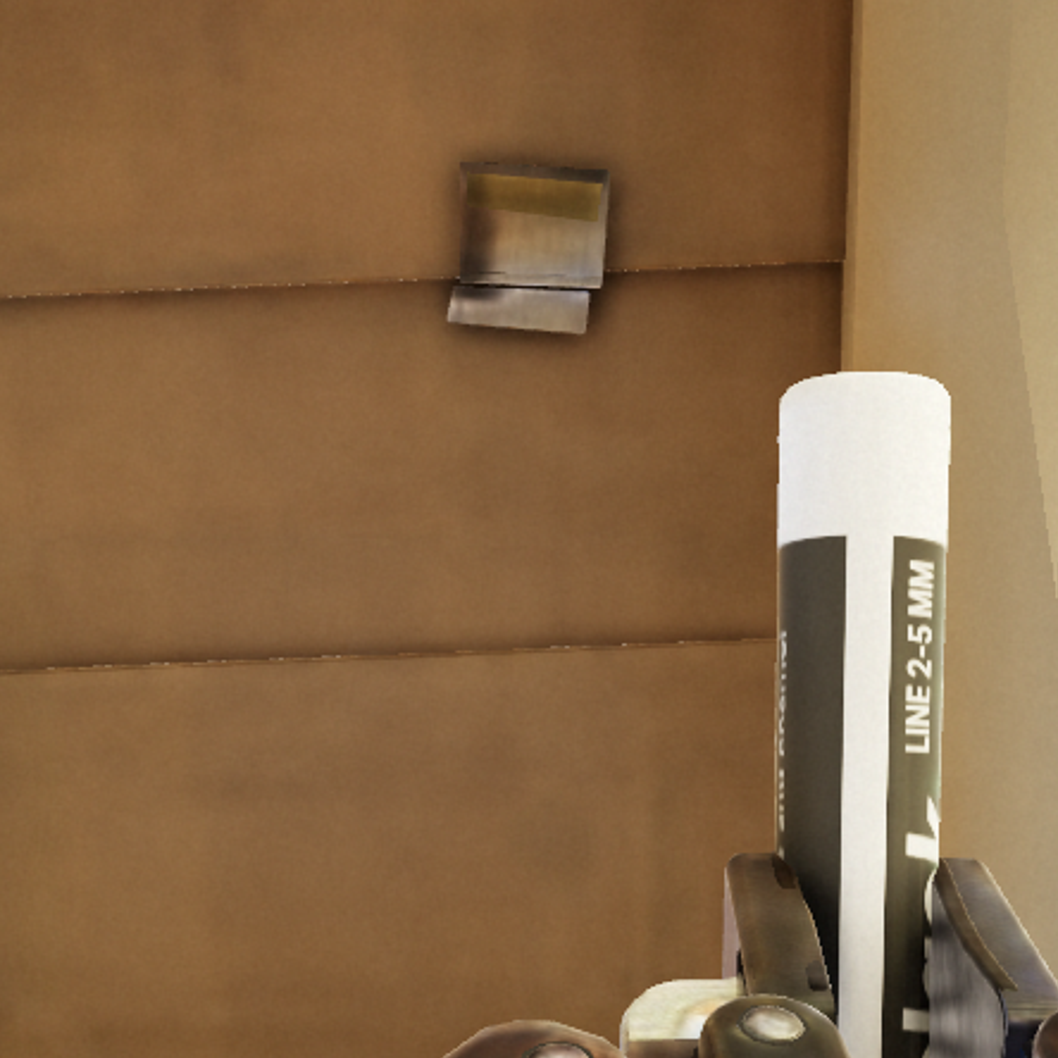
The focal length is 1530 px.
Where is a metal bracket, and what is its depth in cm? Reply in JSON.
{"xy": [518, 215], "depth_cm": 41.8}
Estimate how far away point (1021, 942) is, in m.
0.14
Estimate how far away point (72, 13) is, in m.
0.41
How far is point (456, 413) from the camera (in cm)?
44.1
